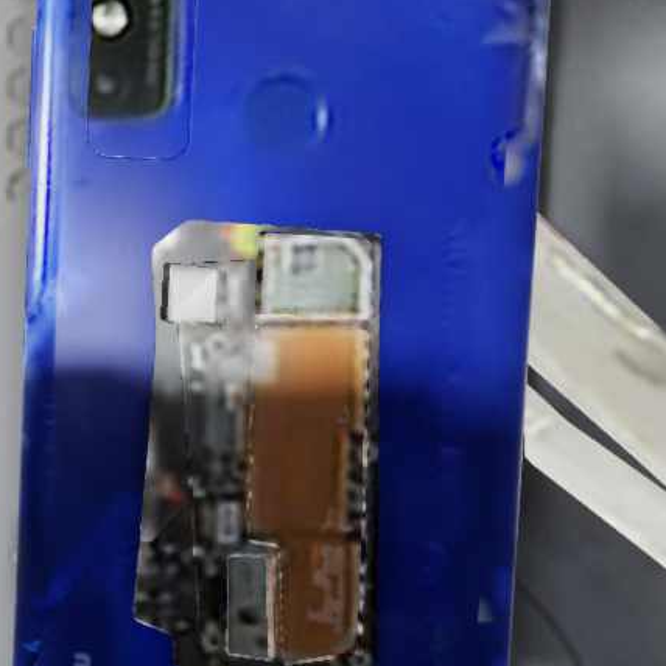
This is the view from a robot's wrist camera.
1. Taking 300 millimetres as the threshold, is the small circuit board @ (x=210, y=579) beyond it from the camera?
No
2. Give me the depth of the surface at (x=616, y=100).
195 millimetres
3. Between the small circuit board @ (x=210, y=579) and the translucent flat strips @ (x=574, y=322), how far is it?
69 millimetres
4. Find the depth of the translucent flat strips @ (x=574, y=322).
190 millimetres
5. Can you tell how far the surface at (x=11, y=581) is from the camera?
191 millimetres
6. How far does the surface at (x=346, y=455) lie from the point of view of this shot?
176 millimetres
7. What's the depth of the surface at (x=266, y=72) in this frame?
174 millimetres
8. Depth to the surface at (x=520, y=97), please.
176 millimetres
